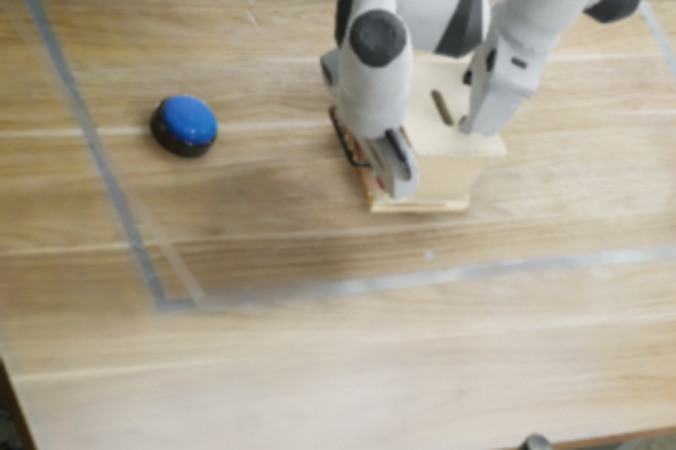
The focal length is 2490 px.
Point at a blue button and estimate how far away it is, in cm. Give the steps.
Position in the image: (173, 120)
Endpoints: (150, 126), (216, 126)
Span in the image = 216 - 150 = 66 px
True span ≈ 8.4 cm
Distance = focal length · true span / span in the image = 2490 · 8.4 / 66 = 316.9 cm
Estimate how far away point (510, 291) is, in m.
3.297
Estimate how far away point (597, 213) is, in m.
3.486
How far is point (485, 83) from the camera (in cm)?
315.8
